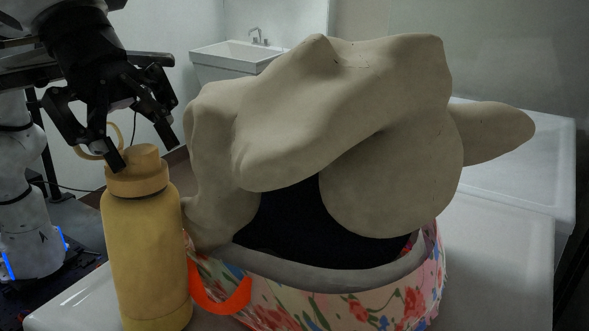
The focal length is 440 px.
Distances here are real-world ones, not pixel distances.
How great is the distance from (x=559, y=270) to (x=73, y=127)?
1.642 meters

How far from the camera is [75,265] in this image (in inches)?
48.51

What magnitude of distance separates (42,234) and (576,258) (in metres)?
1.398

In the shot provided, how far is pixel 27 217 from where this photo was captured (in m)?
1.090

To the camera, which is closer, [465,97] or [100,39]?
[100,39]

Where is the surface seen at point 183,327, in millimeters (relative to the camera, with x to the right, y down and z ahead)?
(-148, 216, 584)

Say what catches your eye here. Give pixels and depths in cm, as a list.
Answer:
- yellow water bottle (155, 270): 51.9 cm
- cream garment (295, 116): 38.9 cm

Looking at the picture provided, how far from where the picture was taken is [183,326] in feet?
1.918

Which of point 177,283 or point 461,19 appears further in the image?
point 461,19

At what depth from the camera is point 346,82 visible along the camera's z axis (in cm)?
39.9

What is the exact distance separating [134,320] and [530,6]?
1.430 meters

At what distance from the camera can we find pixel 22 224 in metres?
1.089

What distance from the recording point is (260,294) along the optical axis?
1.725 ft

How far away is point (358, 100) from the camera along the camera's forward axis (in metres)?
0.390

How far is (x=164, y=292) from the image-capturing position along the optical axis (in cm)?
53.9

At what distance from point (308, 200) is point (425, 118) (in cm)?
17.3

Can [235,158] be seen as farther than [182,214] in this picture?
No

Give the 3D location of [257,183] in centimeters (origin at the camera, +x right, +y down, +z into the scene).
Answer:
(-3.2, 1.5, 38.2)
